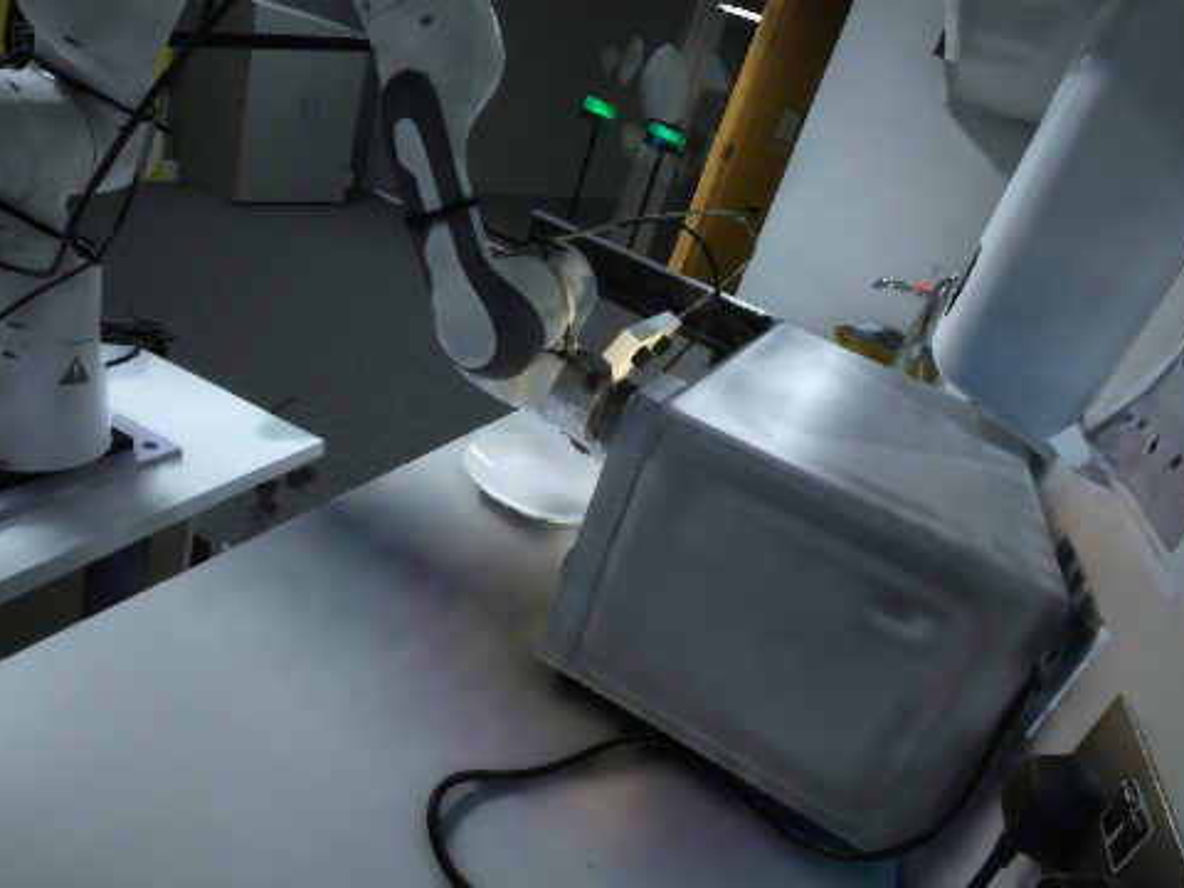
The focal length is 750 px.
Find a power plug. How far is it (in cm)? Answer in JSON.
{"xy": [1056, 793], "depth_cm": 35.5}
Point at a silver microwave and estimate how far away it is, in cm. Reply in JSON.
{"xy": [820, 529], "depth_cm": 47.4}
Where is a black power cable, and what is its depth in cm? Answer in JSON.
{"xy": [442, 862], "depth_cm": 43.8}
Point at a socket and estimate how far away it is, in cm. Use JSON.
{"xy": [1160, 852], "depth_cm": 29.5}
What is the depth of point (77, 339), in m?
0.78
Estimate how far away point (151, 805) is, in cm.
42.0
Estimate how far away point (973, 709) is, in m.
0.47
